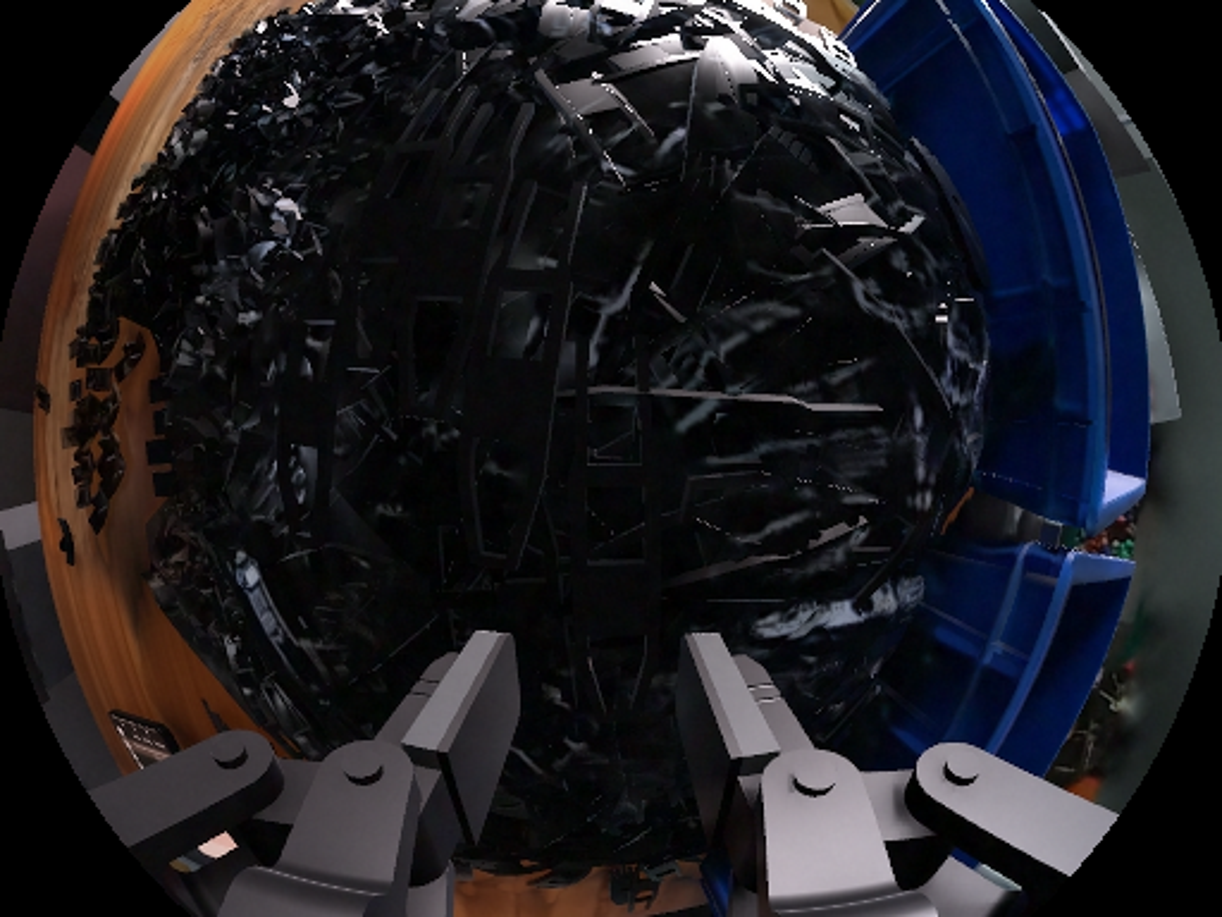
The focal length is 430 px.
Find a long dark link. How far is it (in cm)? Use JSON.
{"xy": [619, 583], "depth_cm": 10.2}
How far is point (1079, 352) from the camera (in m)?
0.089
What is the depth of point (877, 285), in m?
0.110
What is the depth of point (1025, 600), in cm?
10.0
